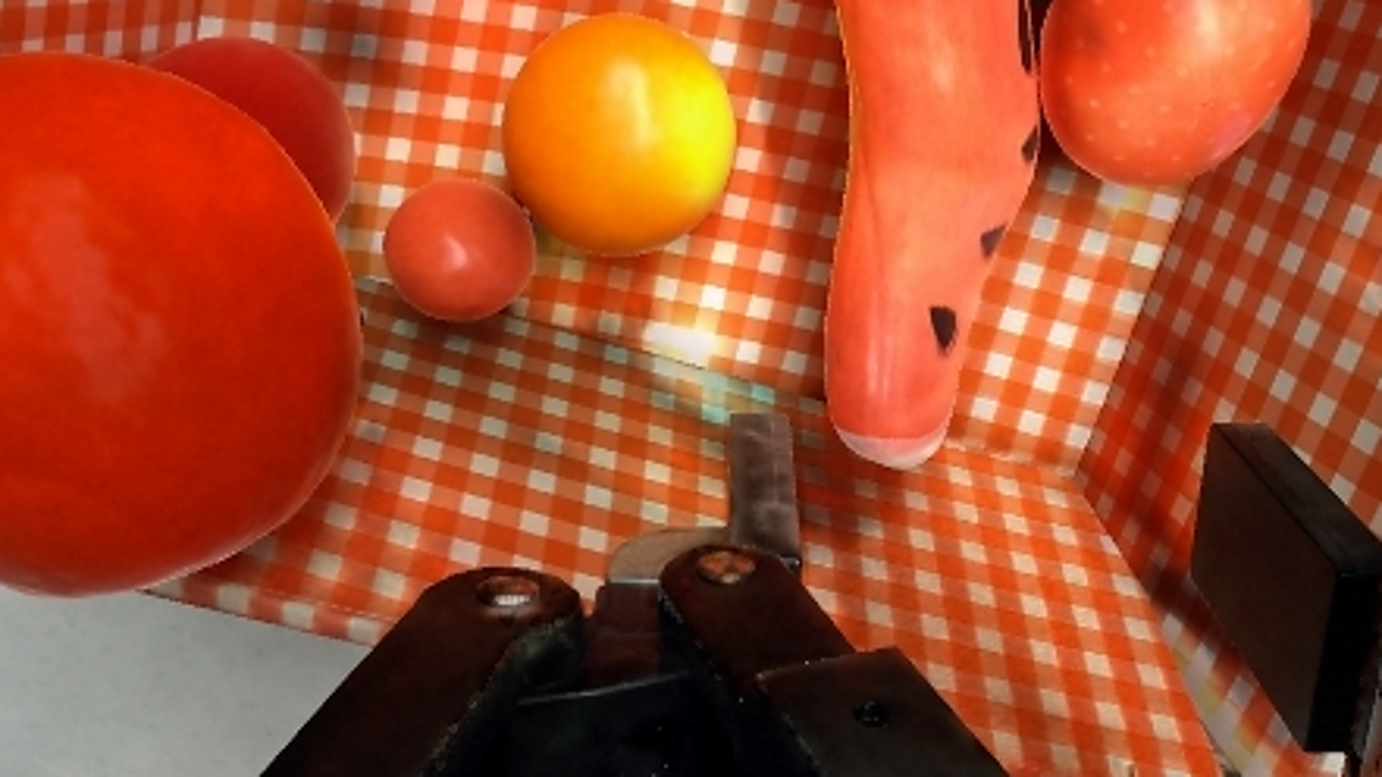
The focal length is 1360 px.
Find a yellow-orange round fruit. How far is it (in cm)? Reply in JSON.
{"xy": [656, 155], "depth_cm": 25.3}
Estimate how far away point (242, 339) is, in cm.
18.1
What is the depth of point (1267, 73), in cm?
22.8
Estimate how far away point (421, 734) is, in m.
0.096
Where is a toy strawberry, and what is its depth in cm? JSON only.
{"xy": [1211, 42], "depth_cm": 22.4}
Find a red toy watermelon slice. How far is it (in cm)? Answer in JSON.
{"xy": [973, 139], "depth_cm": 22.9}
